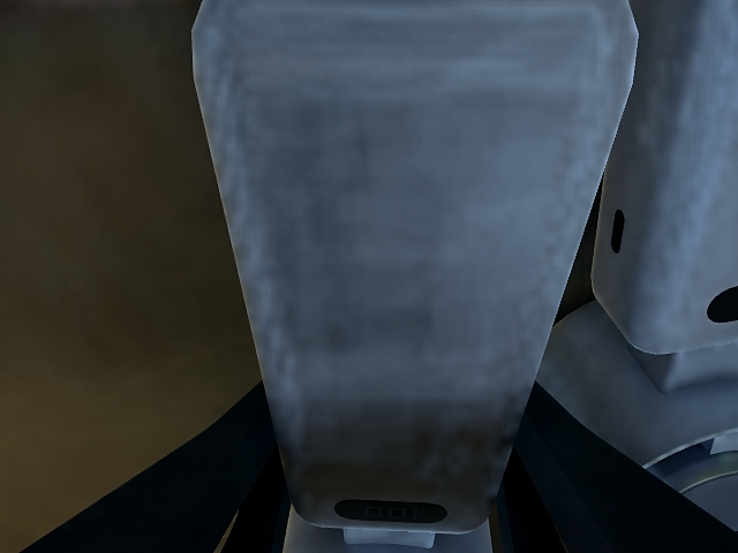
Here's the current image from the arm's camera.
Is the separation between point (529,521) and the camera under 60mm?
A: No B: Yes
A
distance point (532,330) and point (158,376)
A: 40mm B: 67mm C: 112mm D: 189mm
C
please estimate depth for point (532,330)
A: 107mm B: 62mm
B
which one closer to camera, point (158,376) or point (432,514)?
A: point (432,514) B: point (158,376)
A
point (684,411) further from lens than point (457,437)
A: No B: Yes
B
